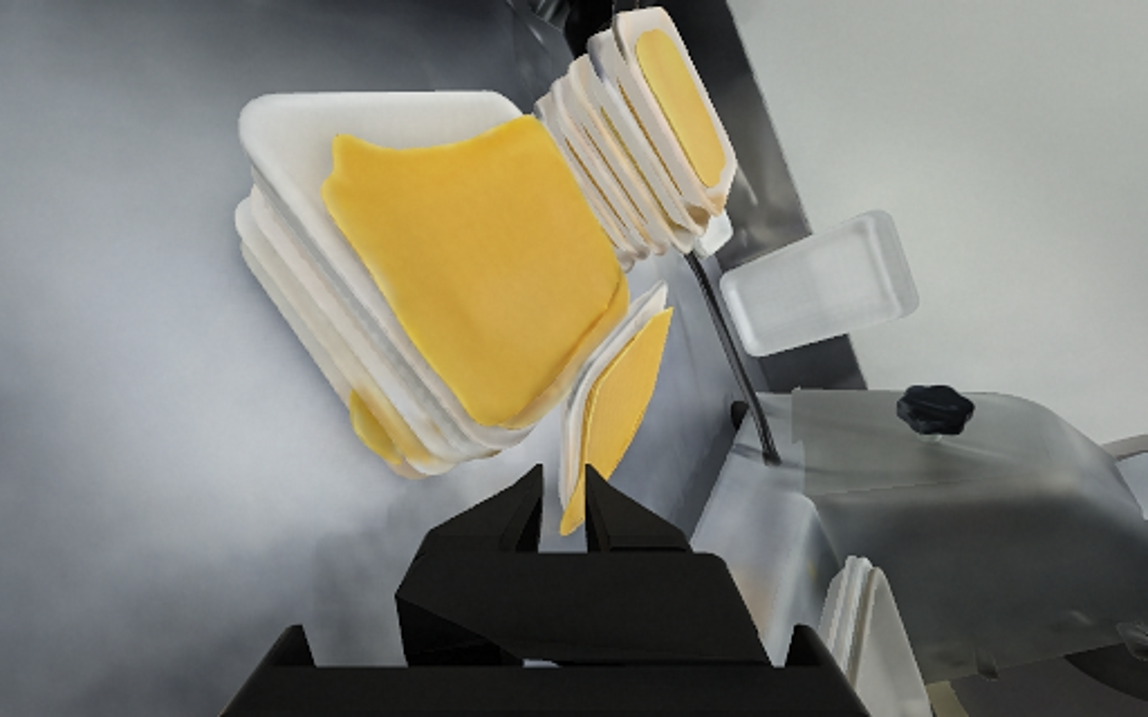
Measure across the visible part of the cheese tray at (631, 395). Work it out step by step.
Real span ~ 14.1 cm
Edge pixels: (558, 488), (665, 300)
Span in pixels = sqrt((665 - 558)**2 + (488 - 300)**2) = 216 px
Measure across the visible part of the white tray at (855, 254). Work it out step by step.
Real span ~ 13.9 cm
Edge pixels: (802, 240), (834, 335)
Span in pixels = sqrt((834 - 802)**2 + (335 - 240)**2) = 100 px
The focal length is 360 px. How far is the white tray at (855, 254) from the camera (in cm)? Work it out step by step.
Distance from the camera = focal length * real span / span in pixels = 360 * 13.9 / 100 = 50.0 cm
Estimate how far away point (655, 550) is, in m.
0.080
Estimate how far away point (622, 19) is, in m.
0.190
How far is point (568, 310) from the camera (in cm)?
17.4
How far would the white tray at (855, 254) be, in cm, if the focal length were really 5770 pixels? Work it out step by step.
Distance from the camera = focal length * real span / span in pixels = 5770 * 13.9 / 100 = 802.0 cm
